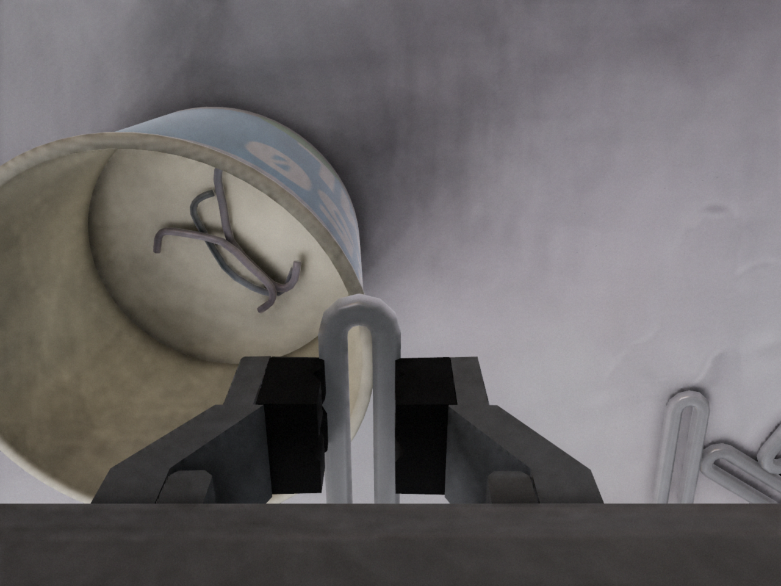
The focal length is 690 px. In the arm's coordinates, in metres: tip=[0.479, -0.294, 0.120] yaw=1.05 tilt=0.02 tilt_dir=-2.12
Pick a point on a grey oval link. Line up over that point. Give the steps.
Grey oval link: pixel (694, 452)
Spot straight below the gripper: (366, 332)
Gap right in the image ~ 0.108 m
Gap up in the image ~ -0.082 m
Image right, in the arm's axes = (cos(yaw), sin(yaw)) = (cos(1.05), sin(1.05)) = (0.498, 0.867)
Image up, in the arm's axes = (-sin(yaw), cos(yaw)) = (-0.867, 0.498)
Move = gap right * image right + gap up * image up = 0.108 * (0.498, 0.867) + (-0.082) * (-0.867, 0.498) = (0.125, 0.053) m
Goal = tip + move = (0.479, -0.294) + (0.125, 0.053) = (0.604, -0.241) m
Distance to move = sqrt(0.125**2 + 0.053**2) = 0.136 m
Lined up before the move (within 0.02 m)? 0.136 >= 0.02, so no
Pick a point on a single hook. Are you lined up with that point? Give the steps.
Single hook: pixel (203, 237)
Spot straight below the gripper: (366, 332)
Gap right in the image ~ -0.050 m
Gap up in the image ~ -0.001 m
Image right, in the arm's axes = (cos(yaw), sin(yaw)) = (cos(1.05), sin(1.05)) = (0.498, 0.867)
Image up, in the arm's axes = (-sin(yaw), cos(yaw)) = (-0.867, 0.498)
Move = gap right * image right + gap up * image up = -0.050 * (0.498, 0.867) + (-0.001) * (-0.867, 0.498) = (-0.024, -0.044) m
Goal = tip + move = (0.479, -0.294) + (-0.024, -0.044) = (0.455, -0.338) m
Distance to move = sqrt((-0.024)**2 + (-0.044)**2) = 0.050 m
Lined up (within 0.02 m)? 0.050 >= 0.02, so no
